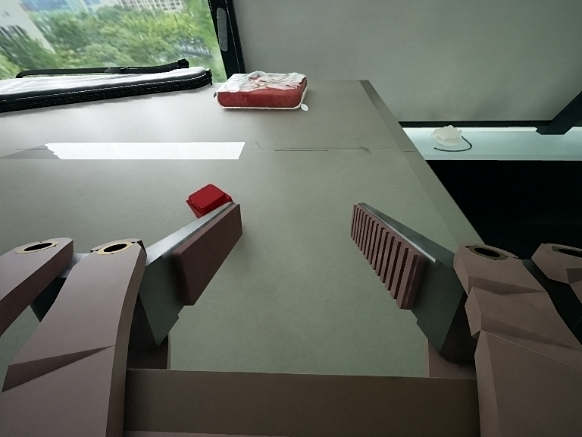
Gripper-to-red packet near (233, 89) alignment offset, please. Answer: Approximately 6 in left and 7 in up.
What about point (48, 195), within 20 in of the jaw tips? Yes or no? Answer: yes
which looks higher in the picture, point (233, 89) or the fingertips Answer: Point (233, 89) is higher in the picture.
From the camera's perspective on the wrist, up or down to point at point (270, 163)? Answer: Shift up, then it points at point (270, 163).
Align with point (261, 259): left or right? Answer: Left!
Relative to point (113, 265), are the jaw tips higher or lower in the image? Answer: In the image, the jaw tips appear higher than point (113, 265).
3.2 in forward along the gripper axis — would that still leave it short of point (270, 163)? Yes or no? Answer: yes
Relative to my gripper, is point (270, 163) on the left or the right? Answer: From what I can see, left.
